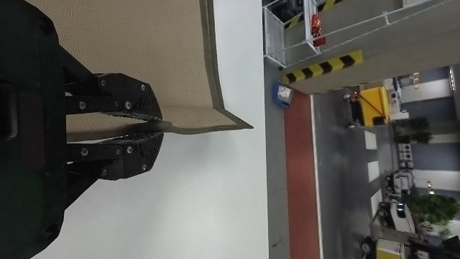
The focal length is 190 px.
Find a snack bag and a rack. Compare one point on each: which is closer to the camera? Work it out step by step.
Snack bag: at (313, 32), depth: about 175.9 cm
Rack: at (268, 50), depth: about 193.5 cm
Depths: 175.9 < 193.5
Closer: snack bag
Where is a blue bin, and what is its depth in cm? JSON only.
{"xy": [276, 96], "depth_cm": 201.3}
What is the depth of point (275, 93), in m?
2.030
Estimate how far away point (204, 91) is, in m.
0.360
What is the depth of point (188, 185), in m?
0.330
